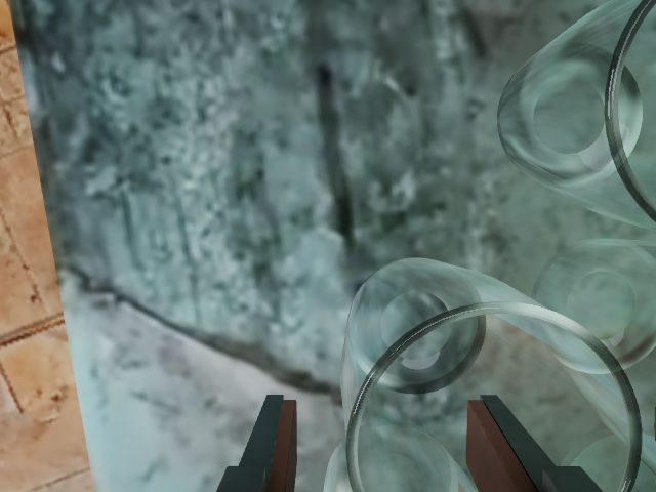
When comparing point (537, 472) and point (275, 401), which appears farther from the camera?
point (275, 401)

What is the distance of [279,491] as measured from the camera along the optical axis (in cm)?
11.8

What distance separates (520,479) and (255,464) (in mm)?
45

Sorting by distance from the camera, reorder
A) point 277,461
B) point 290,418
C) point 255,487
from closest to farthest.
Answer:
point 255,487 → point 277,461 → point 290,418

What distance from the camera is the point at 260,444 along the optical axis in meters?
0.135

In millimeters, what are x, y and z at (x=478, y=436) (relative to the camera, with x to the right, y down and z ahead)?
(31, 39, 150)

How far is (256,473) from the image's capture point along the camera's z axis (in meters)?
0.113

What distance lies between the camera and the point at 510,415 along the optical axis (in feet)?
0.492

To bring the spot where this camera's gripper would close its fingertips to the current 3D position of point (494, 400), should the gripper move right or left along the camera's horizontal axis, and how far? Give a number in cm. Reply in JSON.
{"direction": "right", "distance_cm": 2.4}

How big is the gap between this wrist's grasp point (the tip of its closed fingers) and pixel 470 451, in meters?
0.020

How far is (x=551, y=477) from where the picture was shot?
0.111 m

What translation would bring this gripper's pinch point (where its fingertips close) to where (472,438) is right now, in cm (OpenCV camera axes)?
(1.9, 0.0, -0.6)

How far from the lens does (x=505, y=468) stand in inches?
4.99

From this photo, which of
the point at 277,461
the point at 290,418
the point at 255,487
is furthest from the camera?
the point at 290,418

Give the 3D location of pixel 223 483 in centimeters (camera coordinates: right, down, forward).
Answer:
(-1.6, 3.6, 10.9)

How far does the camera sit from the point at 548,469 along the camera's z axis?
0.114 meters

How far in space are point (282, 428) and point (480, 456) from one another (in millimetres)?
41

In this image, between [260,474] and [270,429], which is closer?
[260,474]

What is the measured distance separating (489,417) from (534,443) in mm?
15

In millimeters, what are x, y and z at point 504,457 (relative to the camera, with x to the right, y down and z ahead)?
(32, 38, 131)

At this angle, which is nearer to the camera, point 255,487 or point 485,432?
point 255,487

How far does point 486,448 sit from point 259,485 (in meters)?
0.053

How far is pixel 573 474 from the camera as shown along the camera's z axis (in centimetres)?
11.2

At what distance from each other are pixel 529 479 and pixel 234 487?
5.0 cm

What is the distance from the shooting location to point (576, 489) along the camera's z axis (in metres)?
0.107
